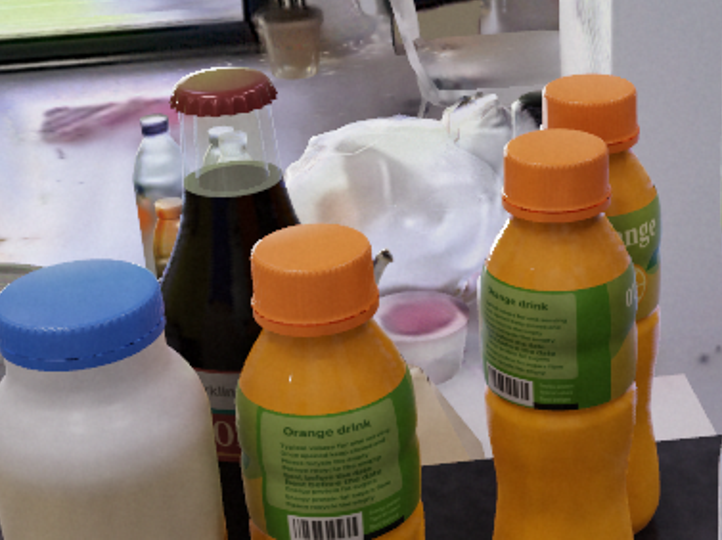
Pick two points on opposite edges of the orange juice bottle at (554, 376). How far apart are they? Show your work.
Physical size ≈ 4.6 cm
Endpoints: (484, 376), (635, 376)
Size in the image = 635 - 484 = 151 px
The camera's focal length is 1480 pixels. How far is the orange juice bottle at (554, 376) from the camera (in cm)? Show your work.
Depth = focal length * physical size / size in the image = 1480 * 4.6 / 151 = 45.1 cm
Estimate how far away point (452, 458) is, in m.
1.291
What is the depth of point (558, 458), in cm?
44.5
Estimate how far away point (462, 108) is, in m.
1.596
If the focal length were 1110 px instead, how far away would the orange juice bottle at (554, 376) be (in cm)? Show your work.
Depth = focal length * physical size / size in the image = 1110 * 4.6 / 151 = 33.8 cm
